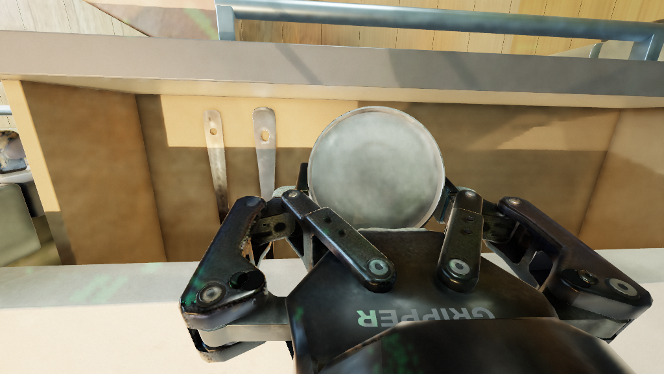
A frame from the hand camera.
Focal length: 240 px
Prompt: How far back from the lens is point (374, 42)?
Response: about 91.6 centimeters

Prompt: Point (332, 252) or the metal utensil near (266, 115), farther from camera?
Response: the metal utensil near (266, 115)

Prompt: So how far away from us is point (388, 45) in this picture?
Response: about 92.2 centimeters

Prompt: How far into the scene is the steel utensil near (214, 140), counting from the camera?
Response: about 28.6 centimeters

